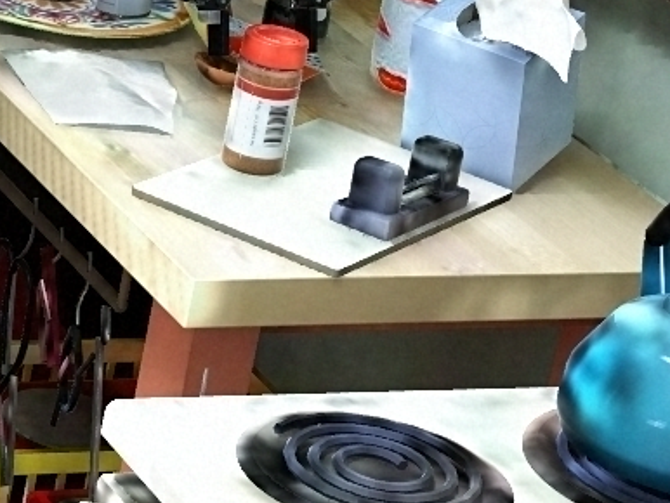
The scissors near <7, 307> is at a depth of 3.0m.
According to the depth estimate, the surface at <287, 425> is 2.3m from the camera.
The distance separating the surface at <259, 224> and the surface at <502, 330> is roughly 0.6m.
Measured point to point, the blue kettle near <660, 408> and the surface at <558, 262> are 0.5m apart.
